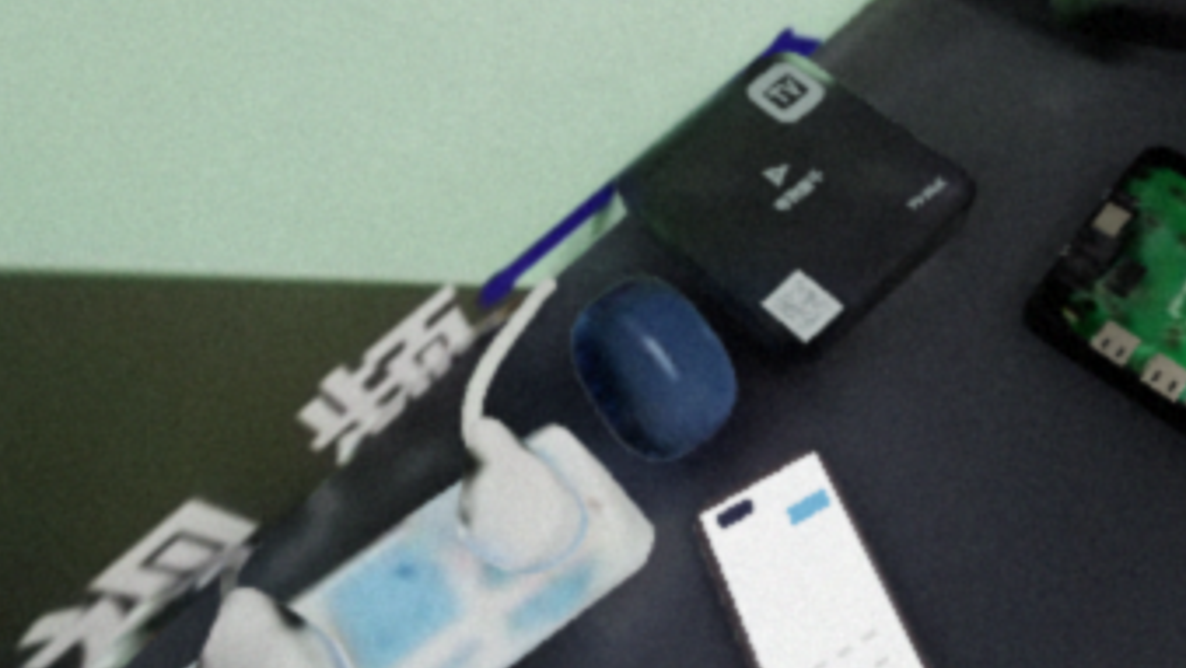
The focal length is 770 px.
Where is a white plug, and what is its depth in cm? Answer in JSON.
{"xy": [502, 470], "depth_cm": 24.3}
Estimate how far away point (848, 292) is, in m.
0.290
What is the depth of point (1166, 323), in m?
0.306
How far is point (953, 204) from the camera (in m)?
0.307
